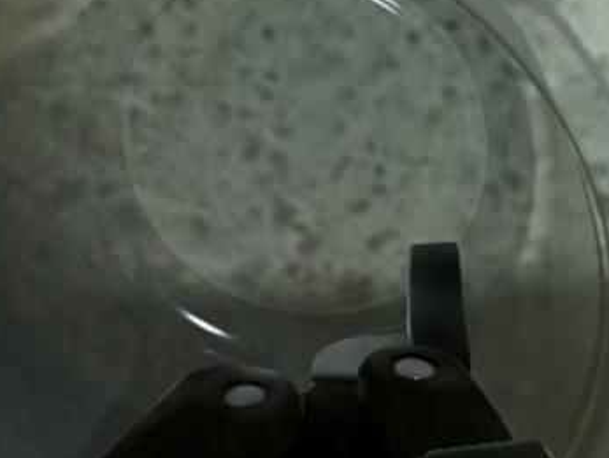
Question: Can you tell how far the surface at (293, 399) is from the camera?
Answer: 11.7 centimeters

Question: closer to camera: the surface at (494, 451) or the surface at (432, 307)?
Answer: the surface at (494, 451)

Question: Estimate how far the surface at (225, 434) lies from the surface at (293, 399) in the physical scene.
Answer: 1.0 centimeters

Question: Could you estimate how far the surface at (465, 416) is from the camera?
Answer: 11.5 centimeters

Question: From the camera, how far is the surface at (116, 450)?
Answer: 11.0 centimeters

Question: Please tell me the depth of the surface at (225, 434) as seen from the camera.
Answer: 11.1 centimeters

